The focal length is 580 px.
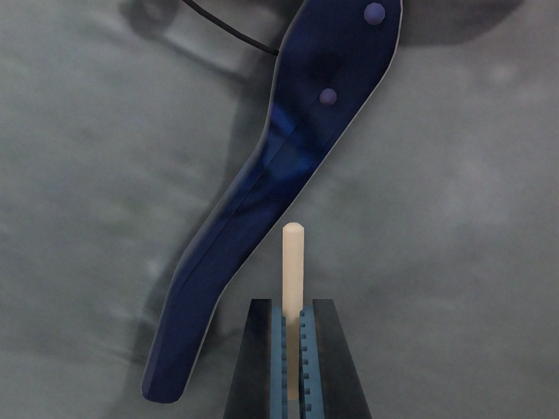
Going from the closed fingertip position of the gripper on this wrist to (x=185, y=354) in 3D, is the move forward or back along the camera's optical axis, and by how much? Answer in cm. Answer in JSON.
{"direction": "forward", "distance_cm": 2.1}

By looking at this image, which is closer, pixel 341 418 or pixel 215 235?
pixel 341 418

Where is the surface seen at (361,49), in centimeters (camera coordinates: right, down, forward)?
(1.8, -3.4, 12.3)

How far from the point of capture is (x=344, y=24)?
4.77 inches

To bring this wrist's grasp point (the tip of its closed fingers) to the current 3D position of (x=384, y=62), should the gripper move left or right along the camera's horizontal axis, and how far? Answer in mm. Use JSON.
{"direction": "right", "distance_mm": 20}

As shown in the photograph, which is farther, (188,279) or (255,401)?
(188,279)

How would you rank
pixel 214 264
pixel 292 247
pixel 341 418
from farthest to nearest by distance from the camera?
1. pixel 214 264
2. pixel 292 247
3. pixel 341 418

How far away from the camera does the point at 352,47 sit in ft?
0.403

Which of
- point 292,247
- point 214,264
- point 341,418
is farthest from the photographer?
point 214,264

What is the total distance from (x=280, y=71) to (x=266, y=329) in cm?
5.5

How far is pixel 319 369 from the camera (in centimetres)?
10.8

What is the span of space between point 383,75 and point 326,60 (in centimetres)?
1.3

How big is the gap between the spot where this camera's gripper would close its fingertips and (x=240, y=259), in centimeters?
2.5

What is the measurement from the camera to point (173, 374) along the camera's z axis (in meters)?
0.155

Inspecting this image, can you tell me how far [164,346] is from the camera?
0.496 ft

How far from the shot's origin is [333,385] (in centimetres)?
10.2

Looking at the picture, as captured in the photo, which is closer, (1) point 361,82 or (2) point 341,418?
(2) point 341,418

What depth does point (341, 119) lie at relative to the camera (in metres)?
0.128

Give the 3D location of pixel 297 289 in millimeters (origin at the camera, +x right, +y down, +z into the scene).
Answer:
(4, 17, 124)

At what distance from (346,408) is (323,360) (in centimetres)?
1.4

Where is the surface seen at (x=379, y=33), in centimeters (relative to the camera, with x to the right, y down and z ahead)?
(2.1, -3.7, 12.2)

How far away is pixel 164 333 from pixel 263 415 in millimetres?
61

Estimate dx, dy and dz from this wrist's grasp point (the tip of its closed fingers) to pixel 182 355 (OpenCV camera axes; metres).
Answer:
(-0.029, 0.006, 0.021)

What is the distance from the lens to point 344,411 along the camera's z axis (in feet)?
0.314

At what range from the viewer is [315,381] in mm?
104

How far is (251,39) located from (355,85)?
1.01 inches

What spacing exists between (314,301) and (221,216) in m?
0.030
